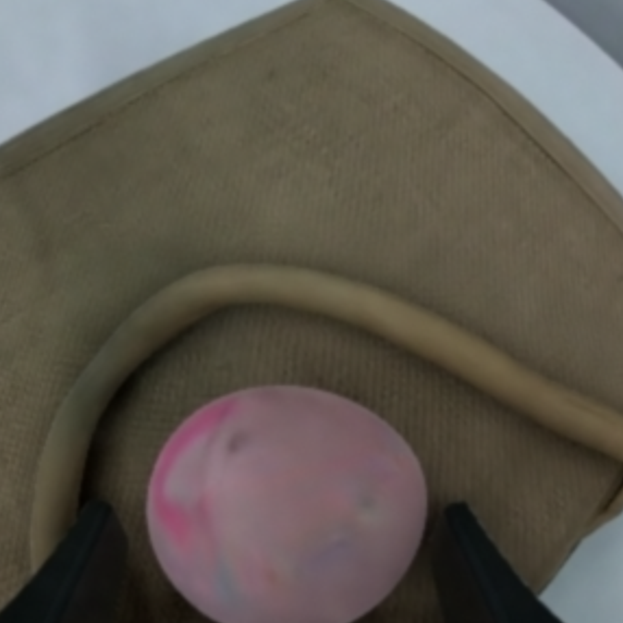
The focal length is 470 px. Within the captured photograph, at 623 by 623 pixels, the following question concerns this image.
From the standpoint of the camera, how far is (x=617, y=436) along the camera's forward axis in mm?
120

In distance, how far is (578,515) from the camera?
120mm

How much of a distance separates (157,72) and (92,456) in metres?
0.163

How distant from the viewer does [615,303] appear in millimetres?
165

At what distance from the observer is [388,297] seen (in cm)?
14.9

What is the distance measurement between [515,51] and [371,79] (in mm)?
158

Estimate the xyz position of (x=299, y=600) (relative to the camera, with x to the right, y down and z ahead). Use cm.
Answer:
(-0.2, 5.8, 8.3)

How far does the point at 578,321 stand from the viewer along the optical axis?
161 mm

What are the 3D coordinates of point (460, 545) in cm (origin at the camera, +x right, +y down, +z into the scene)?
(3.5, 5.5, 9.8)

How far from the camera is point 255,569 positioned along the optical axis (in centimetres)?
8.3

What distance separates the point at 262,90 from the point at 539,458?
0.180 m

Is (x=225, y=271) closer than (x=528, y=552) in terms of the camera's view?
No

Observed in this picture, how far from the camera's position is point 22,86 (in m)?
0.265

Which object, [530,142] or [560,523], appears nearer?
[560,523]

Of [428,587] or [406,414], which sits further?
[406,414]

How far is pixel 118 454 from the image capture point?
0.467 ft

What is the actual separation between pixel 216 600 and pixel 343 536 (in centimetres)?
3.0

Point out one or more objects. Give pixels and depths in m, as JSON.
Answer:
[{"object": "pink ball", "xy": [262, 558], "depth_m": 0.083}]
